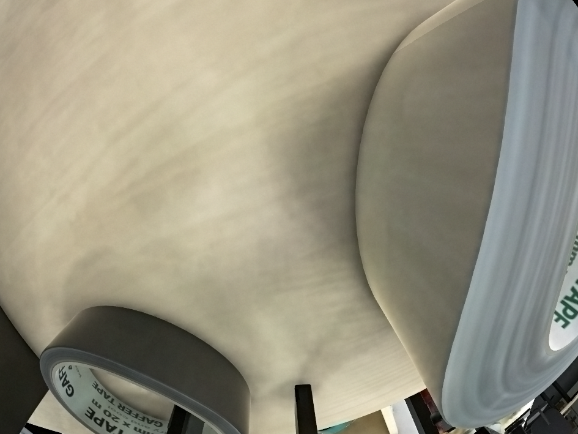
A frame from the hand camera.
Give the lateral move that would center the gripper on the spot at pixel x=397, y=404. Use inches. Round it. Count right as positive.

+8

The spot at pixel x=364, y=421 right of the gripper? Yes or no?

Yes

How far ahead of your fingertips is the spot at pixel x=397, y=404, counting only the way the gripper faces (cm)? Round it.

14

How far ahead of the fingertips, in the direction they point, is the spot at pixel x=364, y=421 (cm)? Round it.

13

